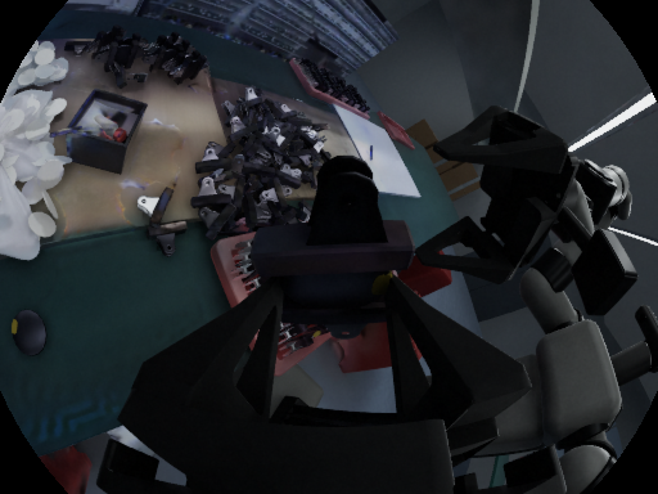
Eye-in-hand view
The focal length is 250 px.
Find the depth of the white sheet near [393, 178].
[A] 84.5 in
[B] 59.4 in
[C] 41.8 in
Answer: [C]
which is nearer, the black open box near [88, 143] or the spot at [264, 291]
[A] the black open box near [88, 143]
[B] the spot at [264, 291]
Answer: [B]
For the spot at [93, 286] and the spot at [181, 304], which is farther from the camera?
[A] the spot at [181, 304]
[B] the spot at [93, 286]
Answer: [A]
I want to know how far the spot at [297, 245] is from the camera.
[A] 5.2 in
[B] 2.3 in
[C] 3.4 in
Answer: [C]
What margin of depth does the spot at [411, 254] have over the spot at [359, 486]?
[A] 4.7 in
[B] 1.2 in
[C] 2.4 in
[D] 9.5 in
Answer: [C]
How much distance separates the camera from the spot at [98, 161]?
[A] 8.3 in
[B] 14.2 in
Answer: [A]
